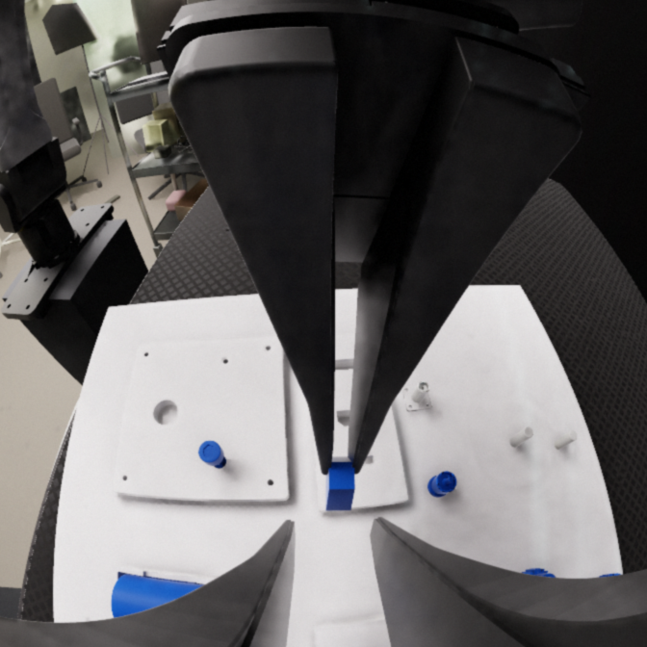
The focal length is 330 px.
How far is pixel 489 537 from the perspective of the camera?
149mm

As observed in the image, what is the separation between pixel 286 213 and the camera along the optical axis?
51mm

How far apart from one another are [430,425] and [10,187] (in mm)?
400

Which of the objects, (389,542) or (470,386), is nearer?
(389,542)

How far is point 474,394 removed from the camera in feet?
0.689

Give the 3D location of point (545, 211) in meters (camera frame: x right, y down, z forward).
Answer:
(0.335, -0.170, 0.400)

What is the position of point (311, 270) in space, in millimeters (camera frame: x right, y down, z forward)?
(-2, -10, 61)

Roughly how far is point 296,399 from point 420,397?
3.10 inches

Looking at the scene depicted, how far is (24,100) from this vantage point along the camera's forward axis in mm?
151

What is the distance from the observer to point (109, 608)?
11.0 cm

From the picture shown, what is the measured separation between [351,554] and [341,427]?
7.4cm

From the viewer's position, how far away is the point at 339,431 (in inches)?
7.25

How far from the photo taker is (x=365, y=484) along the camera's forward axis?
0.165 meters

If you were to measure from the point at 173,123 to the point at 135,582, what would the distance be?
1.701m

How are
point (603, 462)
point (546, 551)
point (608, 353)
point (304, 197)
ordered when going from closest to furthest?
point (304, 197) → point (546, 551) → point (603, 462) → point (608, 353)

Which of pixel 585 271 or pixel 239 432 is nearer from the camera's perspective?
pixel 239 432

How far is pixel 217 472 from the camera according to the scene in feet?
0.544
